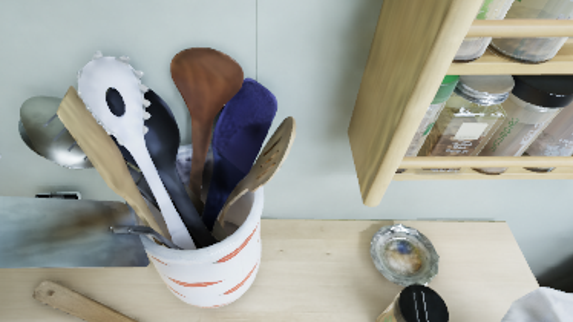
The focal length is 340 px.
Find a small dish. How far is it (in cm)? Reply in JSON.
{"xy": [414, 264], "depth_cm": 47.7}
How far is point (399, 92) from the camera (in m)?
0.238
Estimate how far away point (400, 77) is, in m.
0.235
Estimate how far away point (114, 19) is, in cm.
28.2
